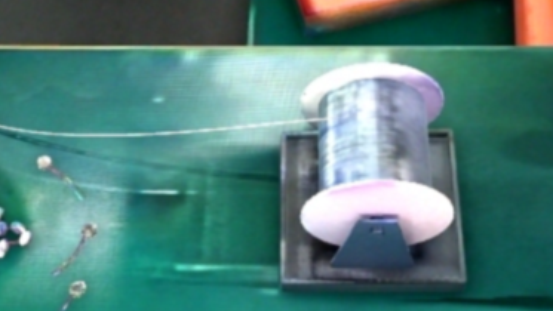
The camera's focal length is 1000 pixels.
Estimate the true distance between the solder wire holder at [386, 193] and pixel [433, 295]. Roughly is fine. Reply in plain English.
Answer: Somewhere around 3 in.
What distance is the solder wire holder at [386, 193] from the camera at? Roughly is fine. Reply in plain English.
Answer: It's 18 in away.
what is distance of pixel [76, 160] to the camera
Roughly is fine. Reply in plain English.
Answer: About 22 in from the camera.
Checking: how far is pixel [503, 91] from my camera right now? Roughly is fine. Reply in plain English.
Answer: Pixel [503, 91] sits about 22 in away.
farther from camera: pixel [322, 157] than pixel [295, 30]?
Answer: no
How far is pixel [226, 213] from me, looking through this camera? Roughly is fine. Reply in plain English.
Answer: The depth is 21 in.
